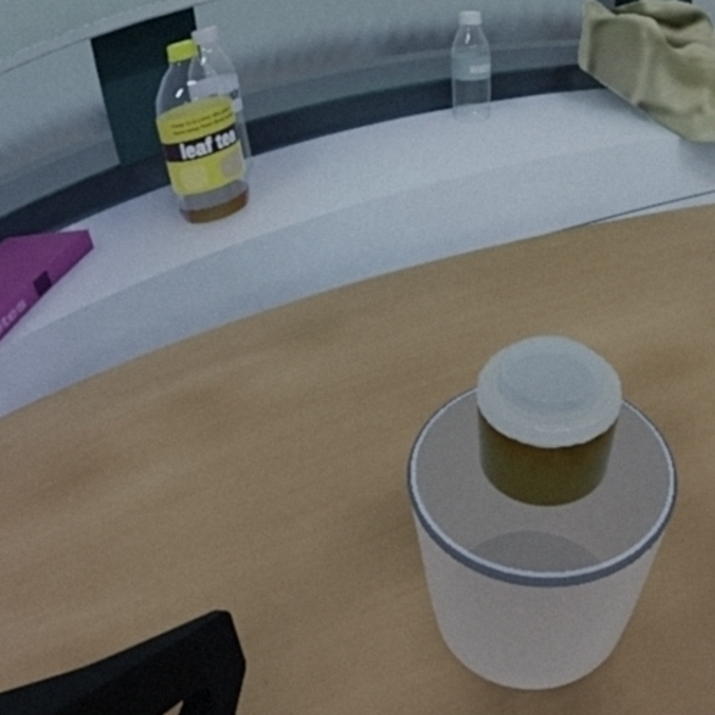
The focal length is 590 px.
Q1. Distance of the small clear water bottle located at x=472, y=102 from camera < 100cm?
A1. Yes.

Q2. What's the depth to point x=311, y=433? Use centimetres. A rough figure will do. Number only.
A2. 27

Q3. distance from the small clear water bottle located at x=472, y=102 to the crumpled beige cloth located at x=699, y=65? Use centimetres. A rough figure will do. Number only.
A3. 35

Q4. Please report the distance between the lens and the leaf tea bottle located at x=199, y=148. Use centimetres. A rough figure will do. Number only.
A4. 59

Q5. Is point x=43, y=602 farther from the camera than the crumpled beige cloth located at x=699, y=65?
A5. No.

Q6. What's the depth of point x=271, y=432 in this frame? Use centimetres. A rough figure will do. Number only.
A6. 27

